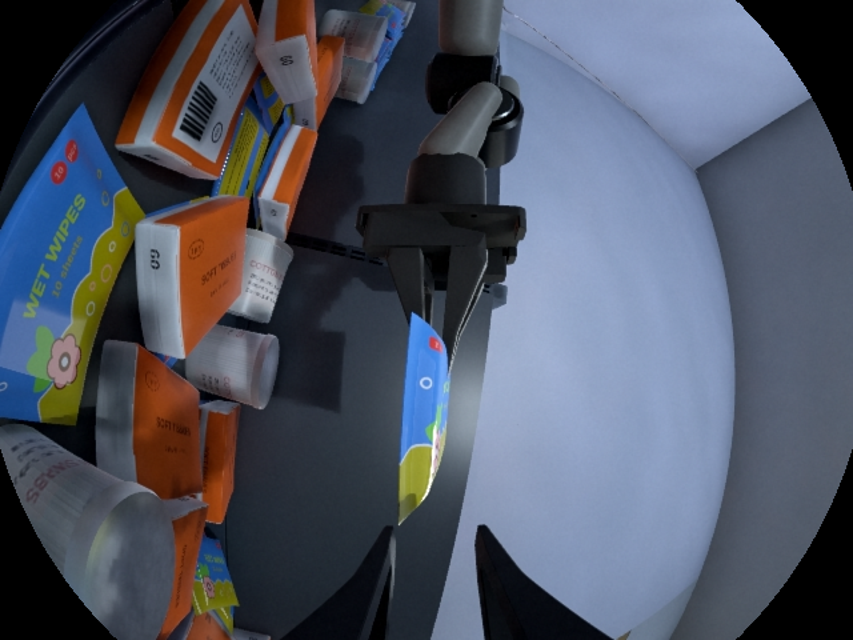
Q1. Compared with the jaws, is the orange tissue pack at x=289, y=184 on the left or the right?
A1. Left.

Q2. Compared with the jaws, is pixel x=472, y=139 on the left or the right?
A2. Right.

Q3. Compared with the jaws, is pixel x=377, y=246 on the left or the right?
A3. Left.

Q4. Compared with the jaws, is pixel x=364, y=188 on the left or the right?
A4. Left.

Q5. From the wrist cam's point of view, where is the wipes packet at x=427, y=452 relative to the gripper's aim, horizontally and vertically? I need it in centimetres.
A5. 0.3 cm to the left; 1.7 cm up.

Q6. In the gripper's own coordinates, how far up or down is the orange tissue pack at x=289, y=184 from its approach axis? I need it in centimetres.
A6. 17.2 cm up.

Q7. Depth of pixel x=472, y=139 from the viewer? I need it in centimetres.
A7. Roughly 17.8 cm.

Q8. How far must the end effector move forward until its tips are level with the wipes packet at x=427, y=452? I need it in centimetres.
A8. Roughly 3.3 cm.

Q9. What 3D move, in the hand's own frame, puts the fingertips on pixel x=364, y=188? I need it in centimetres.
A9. 8.8 cm to the left; 18.5 cm up; 34.1 cm forward.

